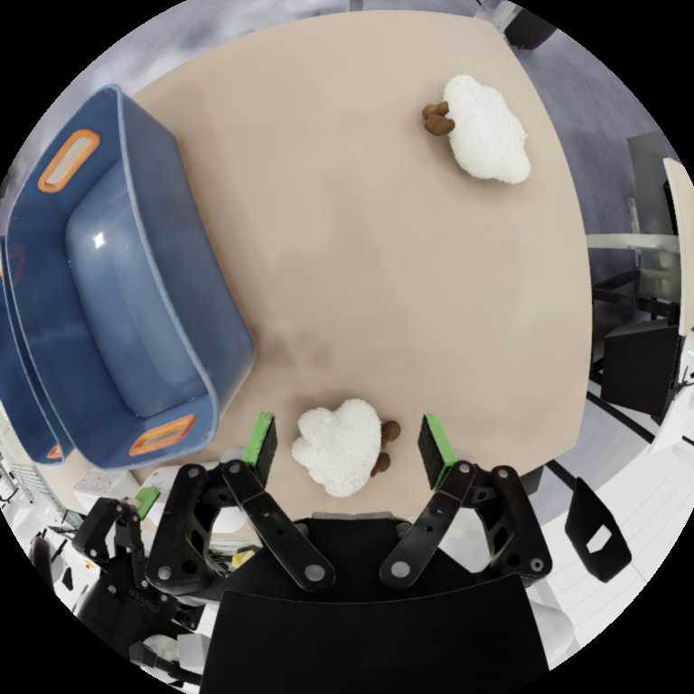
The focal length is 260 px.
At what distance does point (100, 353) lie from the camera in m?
0.199

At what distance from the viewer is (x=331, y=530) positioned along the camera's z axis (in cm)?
7.7

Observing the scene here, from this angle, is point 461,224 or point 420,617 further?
point 461,224

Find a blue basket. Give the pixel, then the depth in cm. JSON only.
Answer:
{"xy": [90, 300], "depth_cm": 18.1}

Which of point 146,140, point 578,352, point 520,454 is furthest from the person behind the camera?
point 520,454

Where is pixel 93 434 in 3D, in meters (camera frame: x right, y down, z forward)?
(-0.246, 0.085, 0.161)

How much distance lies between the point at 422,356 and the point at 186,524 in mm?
203

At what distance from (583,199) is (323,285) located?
5.731 feet

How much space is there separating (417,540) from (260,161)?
254mm

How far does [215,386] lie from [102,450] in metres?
0.182

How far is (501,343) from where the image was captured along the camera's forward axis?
0.716ft

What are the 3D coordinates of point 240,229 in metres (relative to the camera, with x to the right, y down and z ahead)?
(-0.085, -0.094, 0.185)

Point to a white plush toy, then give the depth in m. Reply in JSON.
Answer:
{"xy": [332, 447], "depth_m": 0.199}

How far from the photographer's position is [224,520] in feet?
0.627

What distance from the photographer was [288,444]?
24.2 cm

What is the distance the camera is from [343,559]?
66 mm

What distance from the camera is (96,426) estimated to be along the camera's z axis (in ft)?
0.552

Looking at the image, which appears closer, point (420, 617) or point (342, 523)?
point (420, 617)

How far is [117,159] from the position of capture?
0.141 meters
